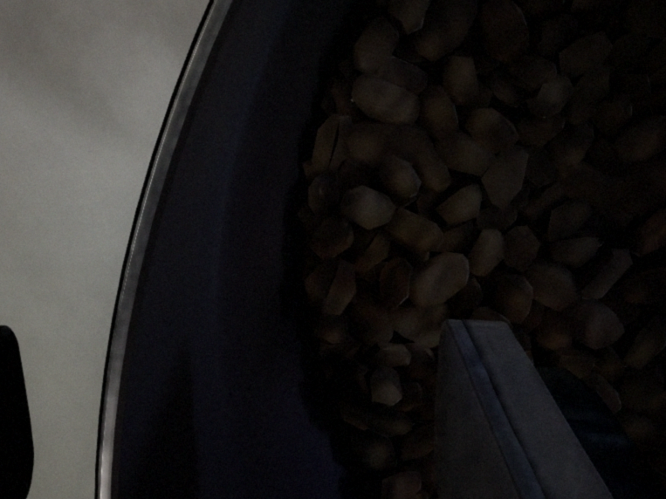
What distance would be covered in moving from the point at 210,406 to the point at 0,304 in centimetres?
7.3

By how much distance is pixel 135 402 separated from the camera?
0.233 feet

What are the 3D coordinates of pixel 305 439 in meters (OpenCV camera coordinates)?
(-0.006, 0.041, 0.171)

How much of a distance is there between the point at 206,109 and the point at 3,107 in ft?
0.37

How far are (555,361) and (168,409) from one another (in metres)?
0.10

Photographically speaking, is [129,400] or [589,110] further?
[589,110]

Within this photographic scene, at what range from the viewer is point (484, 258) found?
16.1cm

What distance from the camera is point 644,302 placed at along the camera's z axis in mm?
164

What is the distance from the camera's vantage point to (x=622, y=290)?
0.539ft

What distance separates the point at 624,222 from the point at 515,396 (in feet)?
0.35

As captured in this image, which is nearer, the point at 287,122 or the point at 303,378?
the point at 287,122

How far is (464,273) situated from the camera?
157mm

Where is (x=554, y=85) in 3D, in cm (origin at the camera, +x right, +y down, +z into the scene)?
(4.2, -3.1, 14.9)

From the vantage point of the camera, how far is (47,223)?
16.9 centimetres

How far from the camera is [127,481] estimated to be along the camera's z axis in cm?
7.1

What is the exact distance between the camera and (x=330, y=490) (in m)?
0.17

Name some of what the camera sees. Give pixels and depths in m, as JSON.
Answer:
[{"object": "beans", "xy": [483, 185], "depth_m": 0.157}]

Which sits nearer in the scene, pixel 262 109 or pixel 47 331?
pixel 262 109
